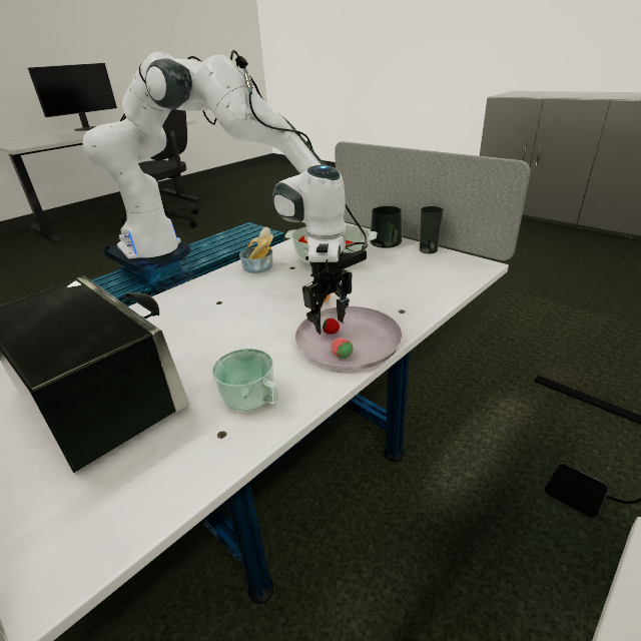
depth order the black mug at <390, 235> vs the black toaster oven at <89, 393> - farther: the black mug
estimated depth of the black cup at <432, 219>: 145 cm
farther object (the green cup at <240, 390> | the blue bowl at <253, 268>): the blue bowl
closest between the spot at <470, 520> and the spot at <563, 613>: the spot at <563, 613>
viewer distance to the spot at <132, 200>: 130 cm
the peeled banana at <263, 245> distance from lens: 142 cm
